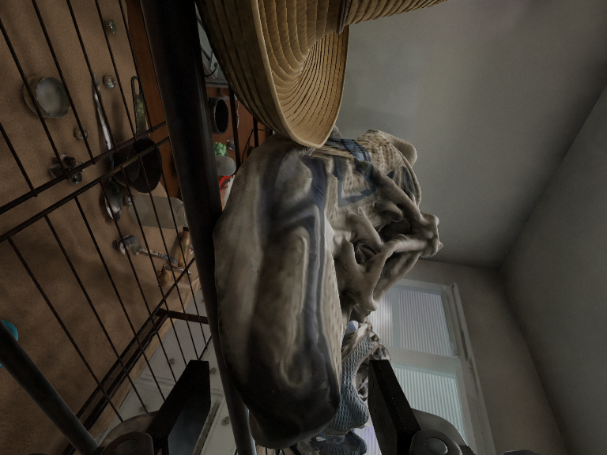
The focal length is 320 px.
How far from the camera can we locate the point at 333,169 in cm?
18.0

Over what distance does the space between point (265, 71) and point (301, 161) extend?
7.9 cm

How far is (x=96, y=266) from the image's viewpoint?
0.464 metres

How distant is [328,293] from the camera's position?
12.4 centimetres

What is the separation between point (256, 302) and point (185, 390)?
1.44 inches

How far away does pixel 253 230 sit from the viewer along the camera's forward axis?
11.8cm

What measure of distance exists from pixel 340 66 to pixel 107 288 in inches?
18.63

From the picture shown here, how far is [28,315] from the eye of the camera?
1.260 feet

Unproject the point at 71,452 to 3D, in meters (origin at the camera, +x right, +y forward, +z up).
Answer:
(-0.319, 0.441, -0.309)

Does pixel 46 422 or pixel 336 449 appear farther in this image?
pixel 46 422

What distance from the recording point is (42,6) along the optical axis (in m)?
0.362

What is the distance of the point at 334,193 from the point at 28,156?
390 mm

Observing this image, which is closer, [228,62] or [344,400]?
[228,62]

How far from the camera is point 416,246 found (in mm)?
192

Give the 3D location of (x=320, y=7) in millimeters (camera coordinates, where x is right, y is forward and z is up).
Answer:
(7, 134, 92)

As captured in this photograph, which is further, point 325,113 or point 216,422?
point 216,422

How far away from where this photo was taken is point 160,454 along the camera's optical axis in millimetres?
85
